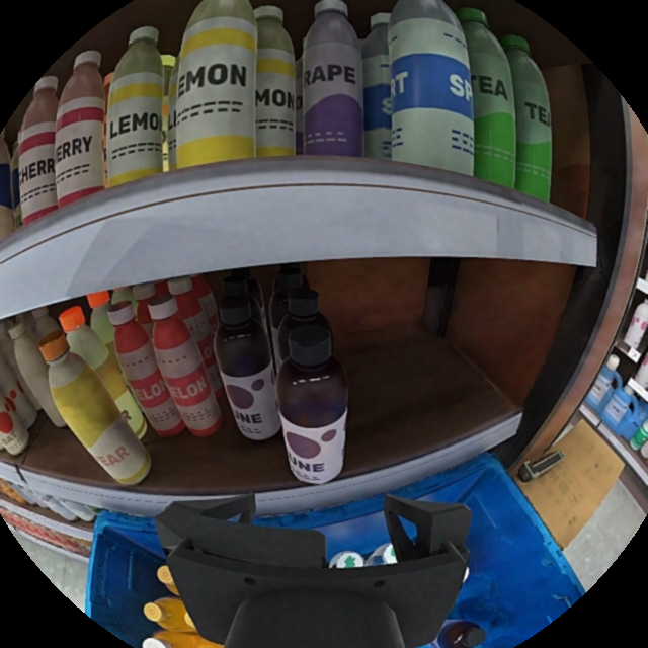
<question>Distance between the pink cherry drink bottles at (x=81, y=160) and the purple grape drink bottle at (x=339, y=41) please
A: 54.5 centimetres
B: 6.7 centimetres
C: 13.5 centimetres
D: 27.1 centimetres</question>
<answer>D</answer>
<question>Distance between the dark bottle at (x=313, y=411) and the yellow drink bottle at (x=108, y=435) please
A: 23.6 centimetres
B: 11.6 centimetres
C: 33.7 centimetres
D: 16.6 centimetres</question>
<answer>A</answer>
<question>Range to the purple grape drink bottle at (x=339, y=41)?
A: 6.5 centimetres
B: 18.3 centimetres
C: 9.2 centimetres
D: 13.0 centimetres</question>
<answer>D</answer>
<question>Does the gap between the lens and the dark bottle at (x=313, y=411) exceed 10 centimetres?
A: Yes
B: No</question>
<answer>A</answer>
